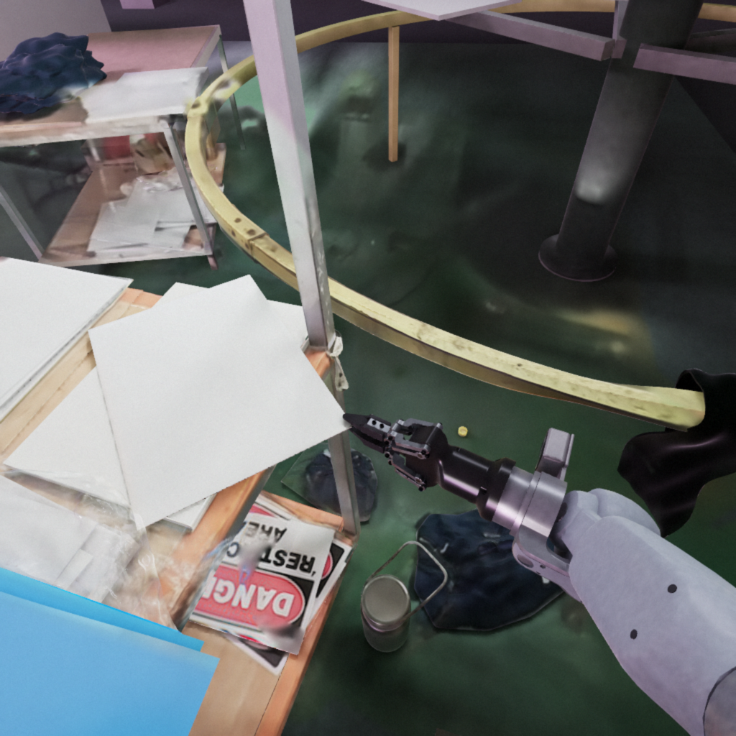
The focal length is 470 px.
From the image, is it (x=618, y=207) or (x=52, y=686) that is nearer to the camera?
(x=52, y=686)

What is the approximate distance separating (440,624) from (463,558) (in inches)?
6.11

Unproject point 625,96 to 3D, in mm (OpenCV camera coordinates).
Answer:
(824, -868, 1515)

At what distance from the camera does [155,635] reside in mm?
369

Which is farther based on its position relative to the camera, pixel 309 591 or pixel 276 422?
pixel 309 591

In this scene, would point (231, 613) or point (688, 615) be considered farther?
point (231, 613)

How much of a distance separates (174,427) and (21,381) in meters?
0.243

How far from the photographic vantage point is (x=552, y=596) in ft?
3.688

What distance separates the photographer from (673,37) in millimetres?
1382

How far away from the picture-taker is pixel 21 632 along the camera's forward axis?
370 millimetres

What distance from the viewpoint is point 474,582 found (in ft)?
3.707

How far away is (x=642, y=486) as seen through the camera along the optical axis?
865 mm

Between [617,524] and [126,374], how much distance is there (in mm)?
590

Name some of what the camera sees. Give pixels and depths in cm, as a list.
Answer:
- danger sign (330, 576): 104.6 cm
- blue sheet (51, 599): 39.0 cm
- white board (175, 379): 62.1 cm

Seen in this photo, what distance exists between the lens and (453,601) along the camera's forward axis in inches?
43.19

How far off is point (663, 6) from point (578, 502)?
1.581 meters

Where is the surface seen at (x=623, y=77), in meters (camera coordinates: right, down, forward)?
(0.804, -0.915, 1.491)

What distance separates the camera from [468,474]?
490mm
